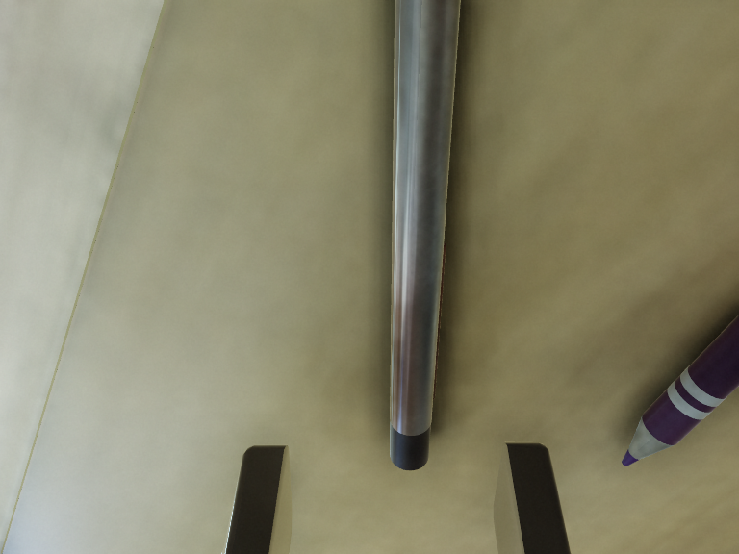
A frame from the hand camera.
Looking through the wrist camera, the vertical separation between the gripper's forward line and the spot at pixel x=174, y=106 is 7 cm up.
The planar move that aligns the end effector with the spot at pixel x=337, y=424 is 1 cm left and 0 cm up.
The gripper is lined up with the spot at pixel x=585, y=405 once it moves 4 cm right and 1 cm up.
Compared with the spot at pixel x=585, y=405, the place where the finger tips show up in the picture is lower.
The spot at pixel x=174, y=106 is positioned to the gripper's left.
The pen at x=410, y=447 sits 13 cm from the camera.
